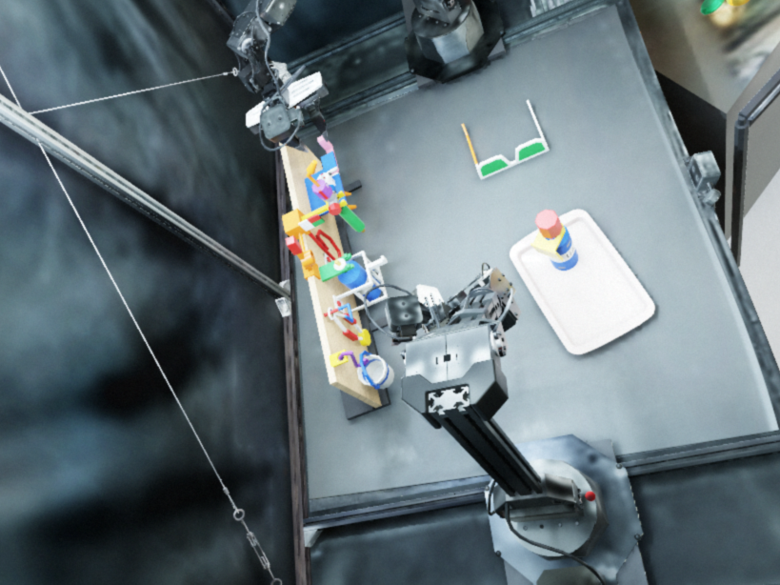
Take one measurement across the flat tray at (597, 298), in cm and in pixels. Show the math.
Physical size ~ 14.9 cm
Opposite edges: (540, 308), (620, 256)
Apparent size = sqrt((620 - 540)**2 + (308 - 256)**2) = 95 px
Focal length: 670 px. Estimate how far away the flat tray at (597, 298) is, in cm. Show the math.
Distance = focal length * physical size / apparent size = 670 * 14.9 / 95 = 105.1 cm
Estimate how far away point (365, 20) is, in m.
1.55
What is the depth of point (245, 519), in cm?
101.6
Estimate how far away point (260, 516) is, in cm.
105.4
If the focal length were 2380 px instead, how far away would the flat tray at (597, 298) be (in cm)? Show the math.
Distance = focal length * physical size / apparent size = 2380 * 14.9 / 95 = 373.3 cm
